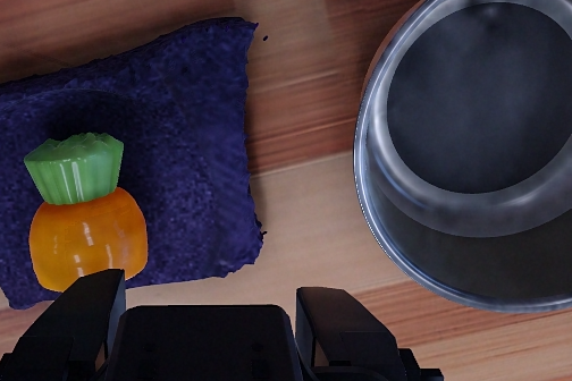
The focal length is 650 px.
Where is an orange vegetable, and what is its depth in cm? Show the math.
Location: (77, 222)
Opposite edges: (32, 220), (134, 200)
Size in the image = sqrt((134 - 32)^2 + (220 - 200)^2) = 104 px
Real size ≈ 3.2 cm
Distance = focal length * real size / size in the image = 650 * 3.2 / 104 = 20.0 cm
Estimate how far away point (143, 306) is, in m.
0.108
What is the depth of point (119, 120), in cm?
22.1
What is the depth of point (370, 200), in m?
0.198
